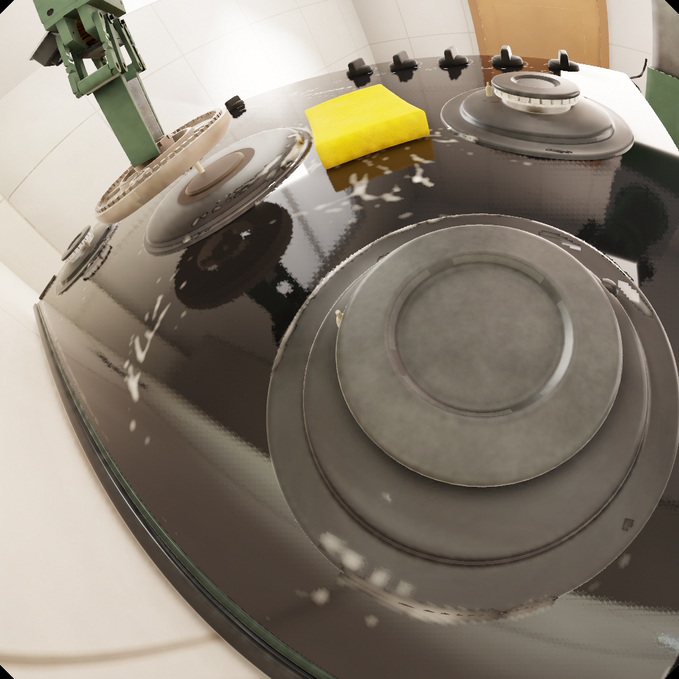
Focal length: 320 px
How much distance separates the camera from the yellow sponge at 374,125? approx. 18.5 centimeters
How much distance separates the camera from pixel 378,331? approx. 9.0 centimeters
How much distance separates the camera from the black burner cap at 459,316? approx. 8.6 centimeters
